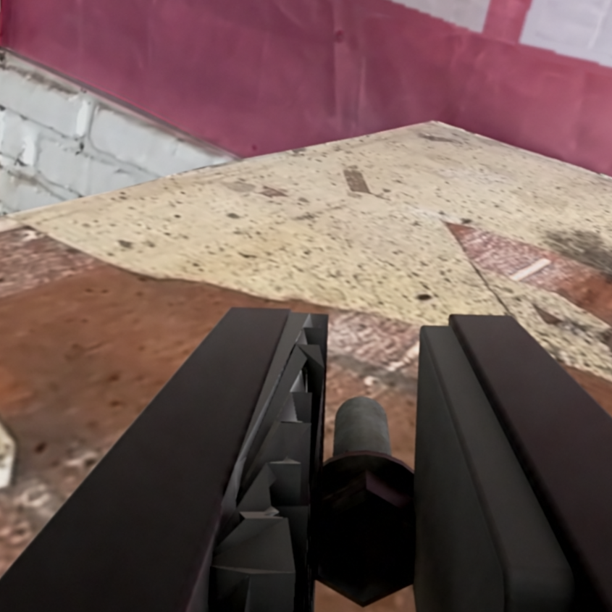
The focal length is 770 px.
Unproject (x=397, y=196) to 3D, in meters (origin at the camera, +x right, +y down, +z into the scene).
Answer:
(0.049, -0.058, 0.406)

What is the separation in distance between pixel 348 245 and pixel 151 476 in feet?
0.963

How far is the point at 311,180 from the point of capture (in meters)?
0.402

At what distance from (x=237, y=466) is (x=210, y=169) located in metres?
0.356

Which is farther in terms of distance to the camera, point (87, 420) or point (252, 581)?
point (87, 420)

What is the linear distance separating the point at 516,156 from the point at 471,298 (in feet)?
0.891

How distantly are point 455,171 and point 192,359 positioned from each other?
17.12 inches

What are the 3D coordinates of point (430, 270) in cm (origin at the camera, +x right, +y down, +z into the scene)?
(5.3, -1.5, 32.3)

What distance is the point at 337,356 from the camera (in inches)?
9.64

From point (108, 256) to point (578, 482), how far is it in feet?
0.829

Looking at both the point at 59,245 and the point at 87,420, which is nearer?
the point at 87,420

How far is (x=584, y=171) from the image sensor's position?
54.2 cm

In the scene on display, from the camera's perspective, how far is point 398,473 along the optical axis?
0.083 meters

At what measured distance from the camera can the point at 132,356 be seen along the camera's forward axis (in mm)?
223

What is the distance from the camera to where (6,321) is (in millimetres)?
226

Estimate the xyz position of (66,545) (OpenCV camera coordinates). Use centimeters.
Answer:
(-1.0, 1.0, 3.4)

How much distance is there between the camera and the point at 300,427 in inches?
1.94

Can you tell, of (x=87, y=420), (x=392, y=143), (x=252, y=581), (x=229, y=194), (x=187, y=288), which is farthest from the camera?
(x=392, y=143)

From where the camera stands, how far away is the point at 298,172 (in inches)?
16.14

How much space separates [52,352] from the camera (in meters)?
0.217

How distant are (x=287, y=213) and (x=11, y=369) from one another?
17.1 centimetres

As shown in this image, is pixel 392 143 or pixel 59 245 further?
pixel 392 143

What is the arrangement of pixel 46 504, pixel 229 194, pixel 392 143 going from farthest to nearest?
1. pixel 392 143
2. pixel 229 194
3. pixel 46 504
